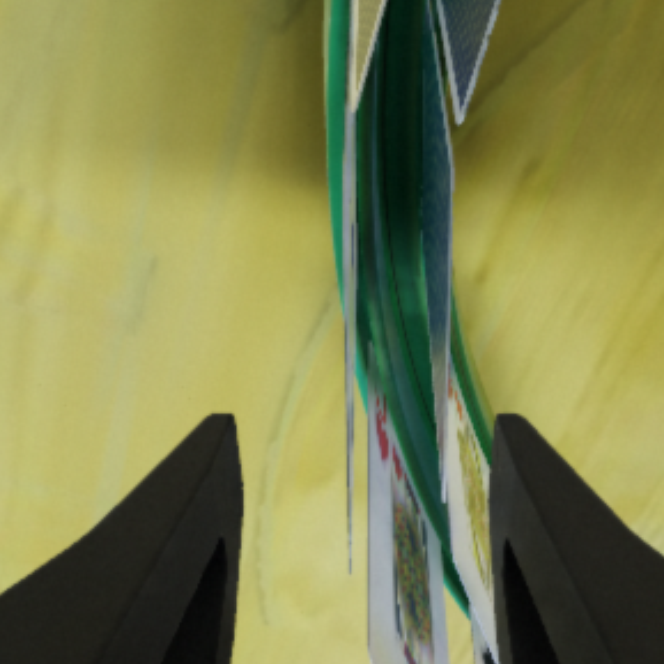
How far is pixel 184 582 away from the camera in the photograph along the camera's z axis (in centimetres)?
8.9

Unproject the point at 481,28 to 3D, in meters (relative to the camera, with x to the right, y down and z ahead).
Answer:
(0.018, -0.037, 0.124)

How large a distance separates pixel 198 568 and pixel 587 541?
3.7cm

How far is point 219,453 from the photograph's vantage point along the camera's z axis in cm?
10.4

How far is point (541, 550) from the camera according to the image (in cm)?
8.6

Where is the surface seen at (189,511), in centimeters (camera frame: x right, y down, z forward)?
(-1.3, 1.6, 9.0)

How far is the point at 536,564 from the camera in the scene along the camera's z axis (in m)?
0.088

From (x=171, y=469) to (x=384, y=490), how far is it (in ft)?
0.347

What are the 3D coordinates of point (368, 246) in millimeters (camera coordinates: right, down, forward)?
(7, -16, 195)

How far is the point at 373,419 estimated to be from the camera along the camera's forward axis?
0.205 meters

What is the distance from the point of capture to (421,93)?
215mm

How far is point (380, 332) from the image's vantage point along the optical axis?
0.206m

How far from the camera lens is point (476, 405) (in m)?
0.246

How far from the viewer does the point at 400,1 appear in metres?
0.190
